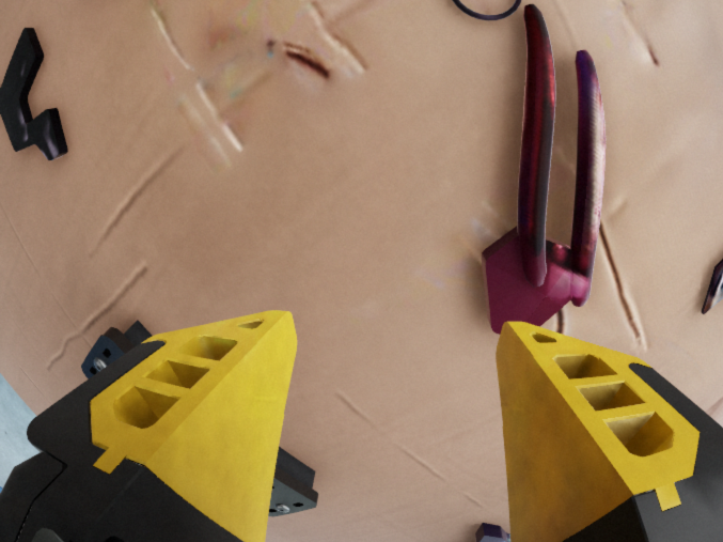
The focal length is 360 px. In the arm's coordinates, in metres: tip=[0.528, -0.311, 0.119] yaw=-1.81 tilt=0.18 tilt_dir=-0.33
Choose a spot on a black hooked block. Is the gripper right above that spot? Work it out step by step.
Black hooked block: pixel (49, 123)
Spot straight below the gripper: (398, 226)
Offset right in the image ≈ -0.216 m
Offset up in the image ≈ 0.066 m
Image right, in the arm's axes = (cos(yaw), sin(yaw)) = (cos(-1.81), sin(-1.81)) = (-0.237, -0.972)
Image up, in the arm's axes = (-sin(yaw), cos(yaw)) = (0.972, -0.237)
Move = offset right · image right + offset up · image up = -0.216 · (-0.237, -0.972) + 0.066 · (0.972, -0.237) = (0.115, 0.194) m
Target = tip + move = (0.528, -0.311) + (0.115, 0.194) = (0.643, -0.117) m
Length of the move = √(0.115² + 0.194²) = 0.226 m
Lined up (within 0.02 m)? 0.226 ≥ 0.02, so no
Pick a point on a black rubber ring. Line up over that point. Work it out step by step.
Black rubber ring: pixel (456, 1)
Spot straight below the gripper: (398, 226)
Offset right in the image ≈ 0.020 m
Offset up in the image ≈ 0.105 m
Image right, in the arm's axes = (cos(yaw), sin(yaw)) = (cos(-1.81), sin(-1.81)) = (-0.237, -0.972)
Image up, in the arm's axes = (-sin(yaw), cos(yaw)) = (0.972, -0.237)
Move = offset right · image right + offset up · image up = 0.020 · (-0.237, -0.972) + 0.105 · (0.972, -0.237) = (0.097, -0.044) m
Target = tip + move = (0.528, -0.311) + (0.097, -0.044) = (0.625, -0.355) m
Length of the move = √(0.097² + (-0.044)²) = 0.107 m
Lined up before the move (within 0.02 m)? 0.107 ≥ 0.02, so no
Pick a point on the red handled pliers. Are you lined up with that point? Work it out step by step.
Red handled pliers: pixel (535, 293)
Spot straight below the gripper: (398, 226)
Offset right in the image ≈ 0.068 m
Offset up in the image ≈ -0.028 m
Image right, in the arm's axes = (cos(yaw), sin(yaw)) = (cos(-1.81), sin(-1.81)) = (-0.237, -0.972)
Image up, in the arm's axes = (-sin(yaw), cos(yaw)) = (0.972, -0.237)
Move = offset right · image right + offset up · image up = 0.068 · (-0.237, -0.972) + (-0.028) · (0.972, -0.237) = (-0.043, -0.059) m
Target = tip + move = (0.528, -0.311) + (-0.043, -0.059) = (0.485, -0.370) m
Length of the move = √((-0.043)² + (-0.059)²) = 0.073 m
Lined up (within 0.02 m)? 0.073 ≥ 0.02, so no
